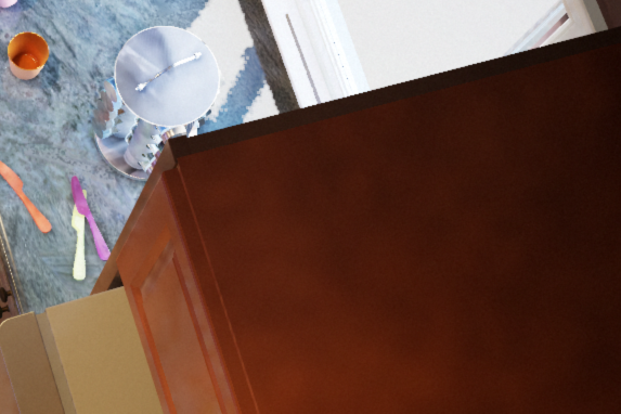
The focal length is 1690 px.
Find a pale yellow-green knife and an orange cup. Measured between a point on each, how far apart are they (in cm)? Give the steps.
Pale yellow-green knife: at (80, 255), depth ~ 312.5 cm
Orange cup: at (27, 62), depth ~ 321.9 cm
Offset in the image plane ~ 37.8 cm
Depth offset = 321.9 - 312.5 = 9.4 cm
Straight-line distance = sqrt(offset in the image plane**2 + depth offset**2) = sqrt(37.8**2 + 9.4**2) = 39.0 cm
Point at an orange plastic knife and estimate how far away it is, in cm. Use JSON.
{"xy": [12, 177], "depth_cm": 314.7}
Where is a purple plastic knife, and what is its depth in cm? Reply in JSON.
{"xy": [78, 194], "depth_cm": 315.9}
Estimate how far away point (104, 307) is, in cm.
231.9
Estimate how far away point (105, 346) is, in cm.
230.3
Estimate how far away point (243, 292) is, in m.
1.823
